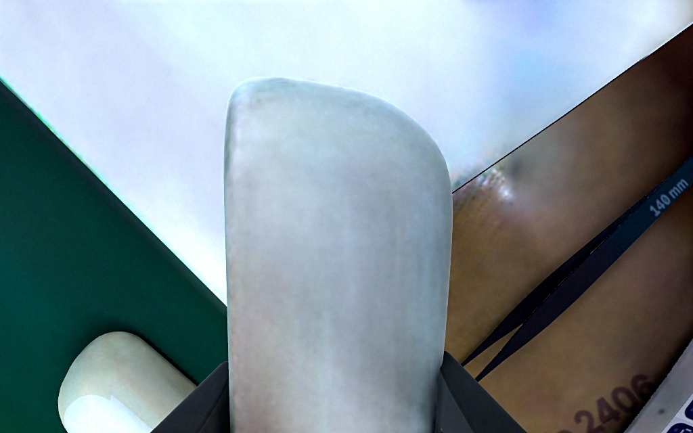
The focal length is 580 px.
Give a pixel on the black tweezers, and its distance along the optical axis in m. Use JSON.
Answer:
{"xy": [568, 288], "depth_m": 0.215}

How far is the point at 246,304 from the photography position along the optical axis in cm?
8.5

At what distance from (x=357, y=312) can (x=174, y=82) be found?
0.482 ft

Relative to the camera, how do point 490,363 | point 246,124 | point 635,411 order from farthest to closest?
1. point 635,411
2. point 490,363
3. point 246,124

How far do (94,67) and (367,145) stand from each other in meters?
0.158

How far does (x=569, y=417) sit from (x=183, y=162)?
0.191 m

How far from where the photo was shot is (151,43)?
0.660 feet

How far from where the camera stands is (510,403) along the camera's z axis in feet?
0.802

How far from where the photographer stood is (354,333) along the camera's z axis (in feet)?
0.292

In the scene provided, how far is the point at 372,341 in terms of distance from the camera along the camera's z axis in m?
0.090

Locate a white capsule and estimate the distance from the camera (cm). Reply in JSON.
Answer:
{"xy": [353, 293], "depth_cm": 8.7}

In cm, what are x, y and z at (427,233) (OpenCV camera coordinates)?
(1.2, 0.3, 8.8)

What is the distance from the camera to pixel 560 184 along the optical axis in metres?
0.215

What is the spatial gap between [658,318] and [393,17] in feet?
0.518

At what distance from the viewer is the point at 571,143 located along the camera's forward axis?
0.210 metres

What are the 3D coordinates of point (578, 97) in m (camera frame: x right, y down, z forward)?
(0.083, -0.043, 0.206)

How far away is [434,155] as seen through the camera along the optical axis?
0.294 feet

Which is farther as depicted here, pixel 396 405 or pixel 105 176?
pixel 105 176

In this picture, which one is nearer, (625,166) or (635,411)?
(625,166)
